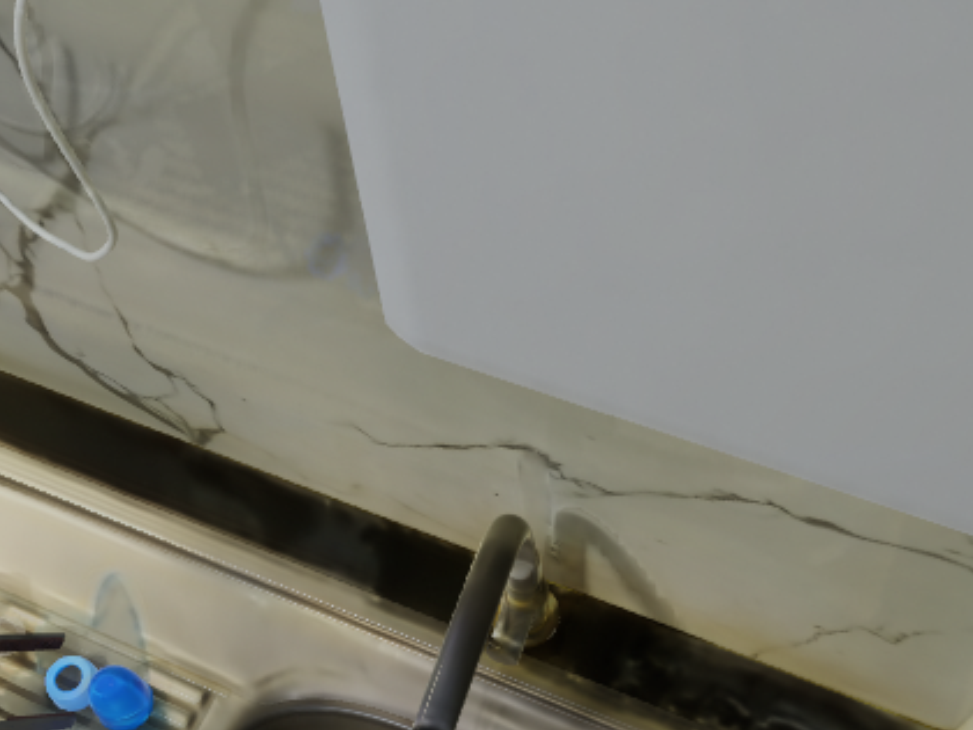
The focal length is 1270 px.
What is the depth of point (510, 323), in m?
0.470
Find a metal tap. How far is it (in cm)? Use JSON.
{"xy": [499, 585], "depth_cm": 84.0}
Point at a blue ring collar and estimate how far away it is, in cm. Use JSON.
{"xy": [86, 670], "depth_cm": 107.3}
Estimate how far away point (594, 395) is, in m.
0.488
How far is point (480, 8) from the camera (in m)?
0.343
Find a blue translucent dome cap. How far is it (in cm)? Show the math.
Location: (114, 707)
Edges: (99, 716), (140, 676)
Apparent span = sqrt((140 - 99)^2 + (716 - 676)^2) = 57 px
Real span: about 4.5 cm
Depth = focal length * real span / apparent span = 1270 * 4.5 / 57 = 100.3 cm
